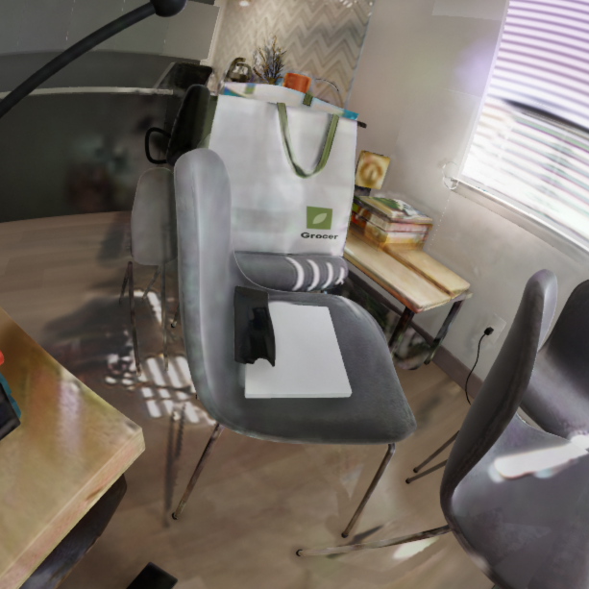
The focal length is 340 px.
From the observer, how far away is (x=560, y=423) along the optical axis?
632mm

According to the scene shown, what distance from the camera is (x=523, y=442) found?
0.59m

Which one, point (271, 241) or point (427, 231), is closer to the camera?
point (271, 241)

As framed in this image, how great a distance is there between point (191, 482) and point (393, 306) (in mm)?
1370

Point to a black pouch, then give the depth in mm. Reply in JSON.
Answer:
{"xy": [255, 325], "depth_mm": 688}

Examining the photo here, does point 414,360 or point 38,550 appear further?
point 414,360

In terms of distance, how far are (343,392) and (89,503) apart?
0.50m

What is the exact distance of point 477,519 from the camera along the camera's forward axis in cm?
42.6

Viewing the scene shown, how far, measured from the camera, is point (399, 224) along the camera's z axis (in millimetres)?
1323

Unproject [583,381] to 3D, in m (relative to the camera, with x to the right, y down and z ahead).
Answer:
(0.955, 0.283, 0.804)

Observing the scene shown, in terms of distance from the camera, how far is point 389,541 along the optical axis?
50.6 cm

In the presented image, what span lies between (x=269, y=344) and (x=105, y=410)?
475mm

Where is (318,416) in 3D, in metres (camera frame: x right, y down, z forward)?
(0.043, 0.216, 0.574)

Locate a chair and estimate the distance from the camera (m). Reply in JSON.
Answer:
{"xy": [206, 323], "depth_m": 0.590}

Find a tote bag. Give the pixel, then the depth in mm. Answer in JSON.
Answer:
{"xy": [311, 148], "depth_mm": 883}

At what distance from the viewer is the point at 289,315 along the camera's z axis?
769 mm

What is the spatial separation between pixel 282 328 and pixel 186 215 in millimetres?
388

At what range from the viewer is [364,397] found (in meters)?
0.64

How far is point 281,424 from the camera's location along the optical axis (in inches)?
21.41

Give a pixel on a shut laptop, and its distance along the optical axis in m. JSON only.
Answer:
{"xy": [296, 331], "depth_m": 0.721}

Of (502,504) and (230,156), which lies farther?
(230,156)

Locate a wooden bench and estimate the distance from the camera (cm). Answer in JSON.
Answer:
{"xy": [416, 286], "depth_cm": 115.3}
